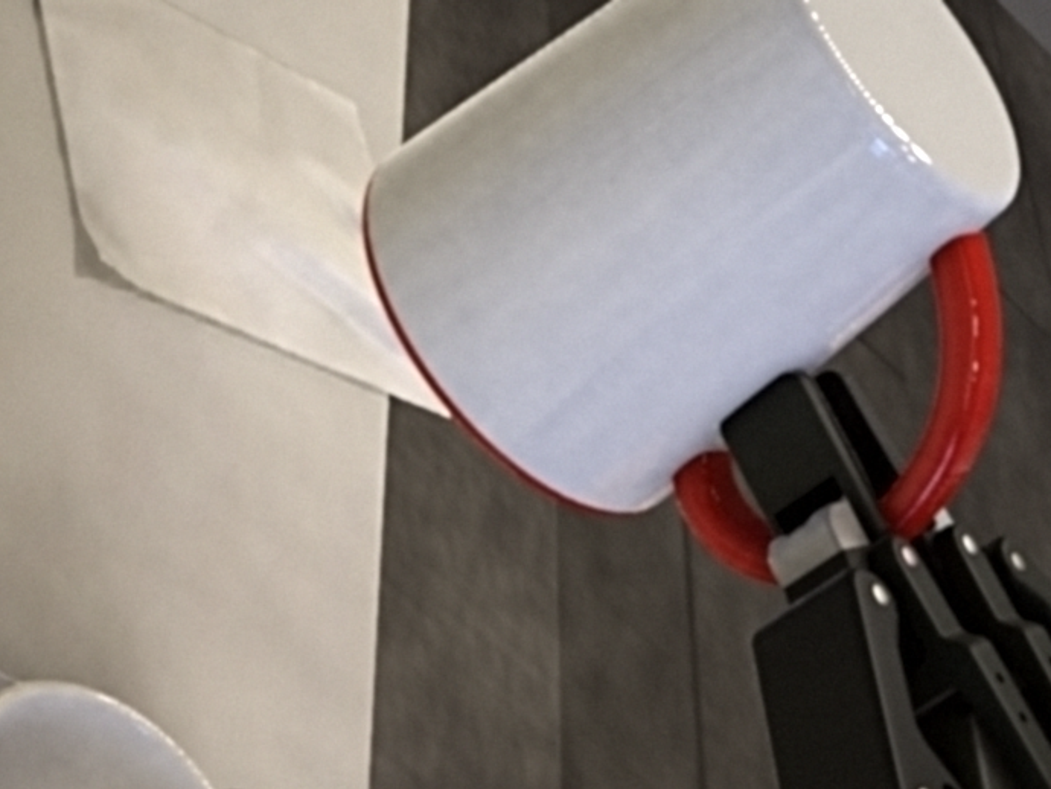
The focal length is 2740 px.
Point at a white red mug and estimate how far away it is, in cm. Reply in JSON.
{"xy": [664, 244], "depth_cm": 53.0}
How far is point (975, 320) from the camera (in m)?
0.544
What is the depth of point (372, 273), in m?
0.554
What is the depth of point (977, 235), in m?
0.550
